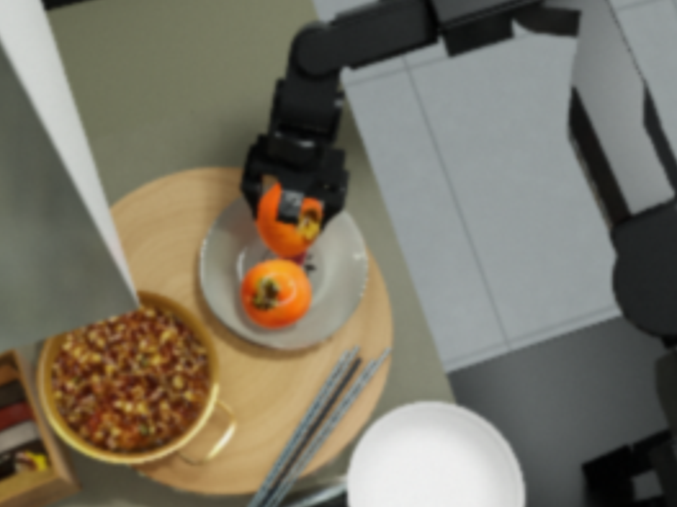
Q: Give me the depth of the brown box seen at (27, 497). (Unit: meters) Round it. Leave out the unit.
A: 1.5
Q: Report the depth value at the orange persimmon seen at (281, 299). (Unit: meters) Round it. Leave out the unit.
A: 1.6
Q: Measure the brown box seen at (27, 497) to the white bowl seen at (456, 497), straight line. (Unit: meters) Round it. Leave out the unit.
A: 0.5
Q: At what distance from the camera does the white bowl seen at (456, 497) appear in meters? Round it. Leave out the unit.
A: 1.7
Q: At what distance from the camera does the surface at (75, 68) appear in meters? Round it. Leave out the unit.
A: 1.8
